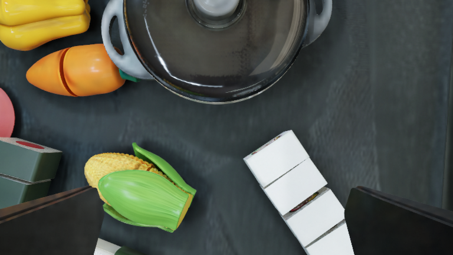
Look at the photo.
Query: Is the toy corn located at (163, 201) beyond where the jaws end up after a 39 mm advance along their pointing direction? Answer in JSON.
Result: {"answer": true}
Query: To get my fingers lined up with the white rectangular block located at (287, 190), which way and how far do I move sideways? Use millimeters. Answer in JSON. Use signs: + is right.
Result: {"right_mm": 41}
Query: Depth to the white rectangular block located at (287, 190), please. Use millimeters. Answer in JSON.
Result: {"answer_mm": 269}
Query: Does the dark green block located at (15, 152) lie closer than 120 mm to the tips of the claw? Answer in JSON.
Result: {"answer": false}
